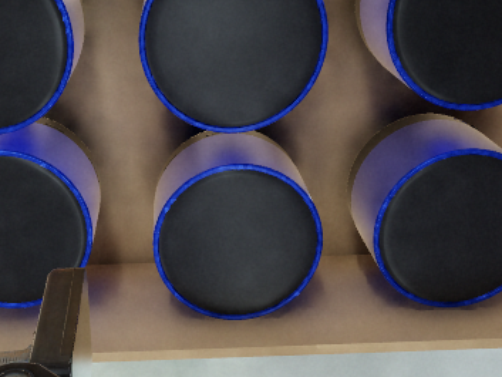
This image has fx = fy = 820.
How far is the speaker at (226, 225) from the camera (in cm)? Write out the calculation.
True size ≈ 5.8 cm
Endpoints: (153, 225), (321, 225)
Apparent size = 321 - 153 = 168 px
Depth = focal length * true size / apparent size = 820 * 5.8 / 168 = 28.3 cm
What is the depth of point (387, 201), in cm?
27.9
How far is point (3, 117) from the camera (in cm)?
26.7
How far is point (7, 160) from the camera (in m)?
0.274
